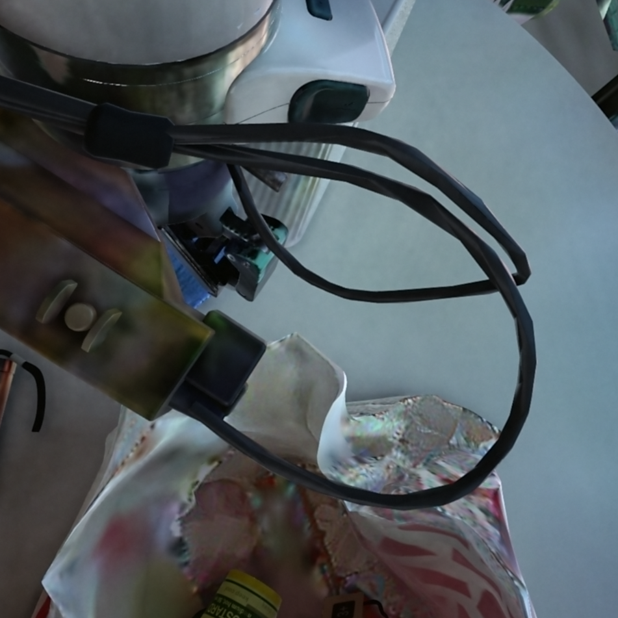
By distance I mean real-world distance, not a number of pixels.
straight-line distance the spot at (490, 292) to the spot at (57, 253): 0.142 m
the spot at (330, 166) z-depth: 0.115 m
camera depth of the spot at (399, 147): 0.104 m
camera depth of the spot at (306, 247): 0.390 m
